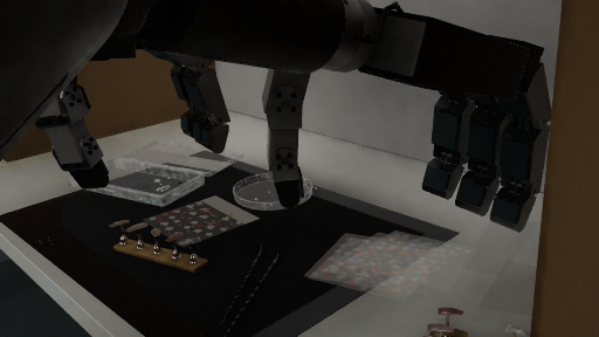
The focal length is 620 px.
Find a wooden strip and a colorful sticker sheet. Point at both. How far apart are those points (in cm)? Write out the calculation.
Wooden strip: at (179, 262), depth ≈ 62.3 cm
Colorful sticker sheet: at (359, 259), depth ≈ 61.4 cm
Gap across the image ≈ 18.1 cm
Depth gap = 62.3 - 61.4 = 0.9 cm
Distance = √(gap across the image² + depth gap²) = √(18.1² + 0.9²) = 18.1 cm
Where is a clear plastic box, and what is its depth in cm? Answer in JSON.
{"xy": [202, 162], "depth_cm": 88.9}
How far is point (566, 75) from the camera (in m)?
0.197
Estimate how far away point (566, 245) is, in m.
0.229
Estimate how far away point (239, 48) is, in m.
0.265
